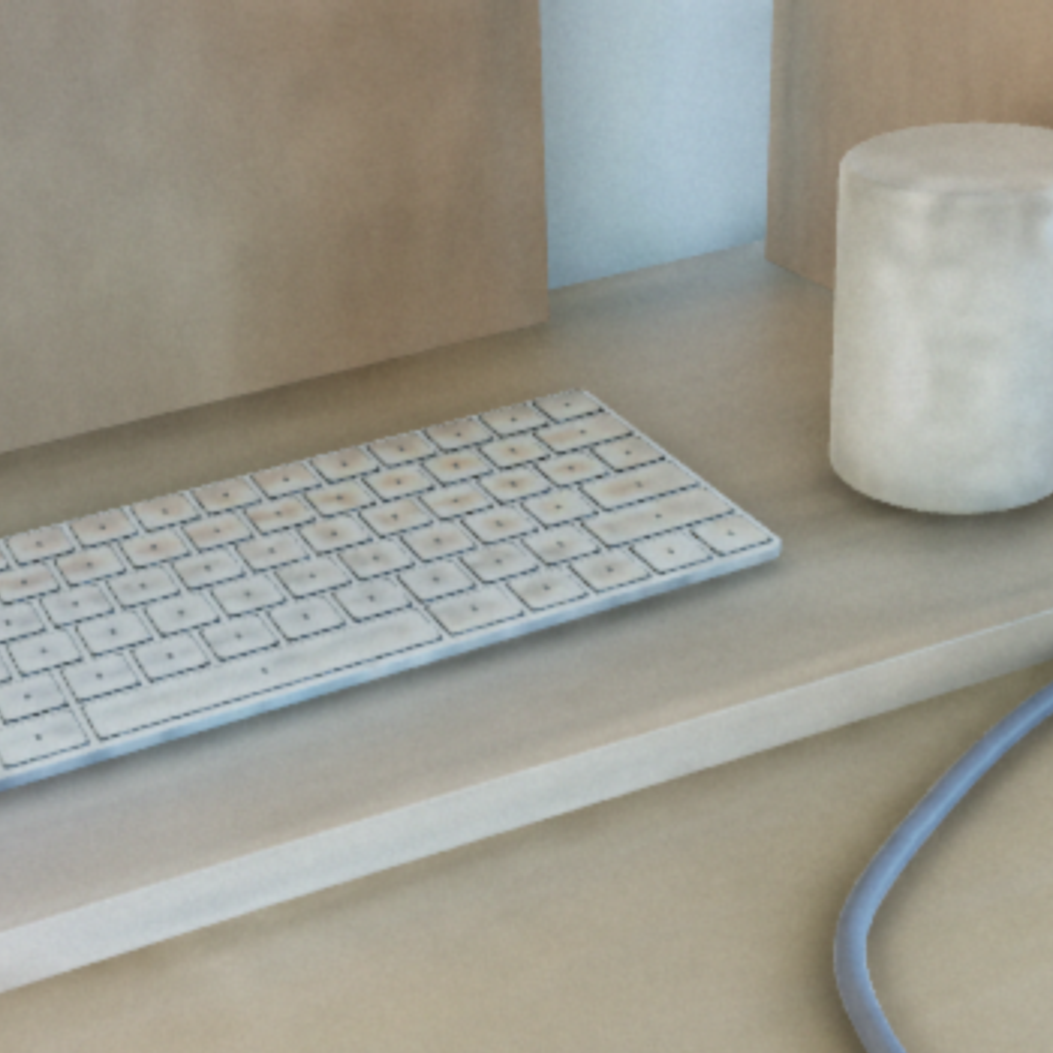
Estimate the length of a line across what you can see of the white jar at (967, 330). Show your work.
Actual span ≈ 10.6 cm
Edge pixels: (961, 514), (974, 124)
Apparent span = √((974 − 961)² + (514 − 124)²) = 390 px
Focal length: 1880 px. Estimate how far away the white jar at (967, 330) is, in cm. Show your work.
Distance = focal length × actual span ÷ apparent span = 1880 × 10.6 ÷ 390 = 51.1 cm
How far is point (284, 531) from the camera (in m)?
0.523
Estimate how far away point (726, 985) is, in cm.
39.0
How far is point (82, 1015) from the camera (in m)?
0.401
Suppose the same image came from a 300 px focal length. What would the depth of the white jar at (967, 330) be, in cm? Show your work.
Distance = focal length × actual span ÷ apparent span = 300 × 10.6 ÷ 390 = 8.2 cm
